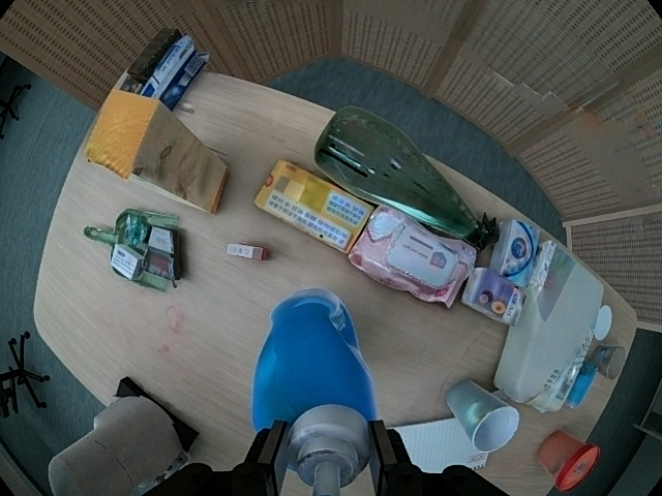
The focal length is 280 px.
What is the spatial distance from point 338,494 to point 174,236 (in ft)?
1.305

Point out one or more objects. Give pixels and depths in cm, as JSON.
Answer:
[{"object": "green bottle", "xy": [351, 158], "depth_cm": 29.8}, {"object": "white tissue pack", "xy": [521, 373], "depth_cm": 30.9}, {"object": "yellow box", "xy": [341, 218], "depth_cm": 36.6}, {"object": "blue pump bottle", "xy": [319, 324], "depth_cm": 14.7}, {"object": "pink wet wipes pack", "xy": [392, 233], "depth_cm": 35.8}]

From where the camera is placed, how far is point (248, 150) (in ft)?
1.295

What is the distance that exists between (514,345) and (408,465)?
14.91 inches

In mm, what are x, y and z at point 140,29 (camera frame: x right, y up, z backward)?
(-573, 656, -503)

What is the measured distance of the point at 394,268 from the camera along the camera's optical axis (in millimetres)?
348

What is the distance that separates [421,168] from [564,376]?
1.332ft

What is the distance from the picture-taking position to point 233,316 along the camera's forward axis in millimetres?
384

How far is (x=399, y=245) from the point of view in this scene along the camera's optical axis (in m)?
0.346

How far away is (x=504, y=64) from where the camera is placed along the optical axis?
0.714 metres

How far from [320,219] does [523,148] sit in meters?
1.225

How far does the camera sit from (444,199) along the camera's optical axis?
12.58 inches

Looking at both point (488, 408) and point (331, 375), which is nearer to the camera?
point (331, 375)

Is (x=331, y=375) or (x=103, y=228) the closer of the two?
(x=331, y=375)

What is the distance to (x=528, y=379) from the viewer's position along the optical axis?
305mm

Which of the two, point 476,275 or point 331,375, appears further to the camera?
point 476,275

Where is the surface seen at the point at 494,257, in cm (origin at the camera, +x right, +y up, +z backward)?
(25.2, -1.5, -37.5)

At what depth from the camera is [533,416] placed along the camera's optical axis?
37.1cm
